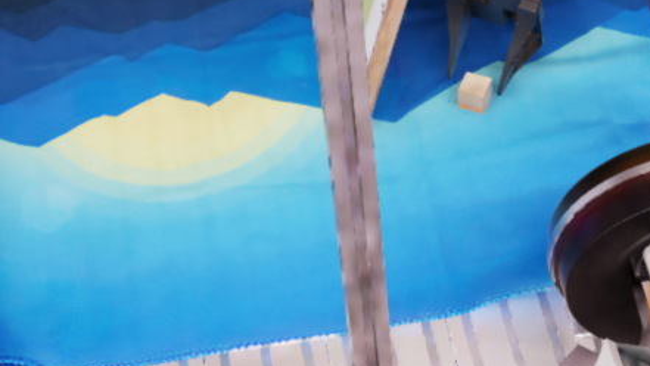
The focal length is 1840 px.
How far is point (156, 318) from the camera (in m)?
1.836
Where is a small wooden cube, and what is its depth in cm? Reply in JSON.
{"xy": [481, 90], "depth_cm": 199.7}
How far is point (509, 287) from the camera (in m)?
1.838
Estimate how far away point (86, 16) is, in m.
2.130
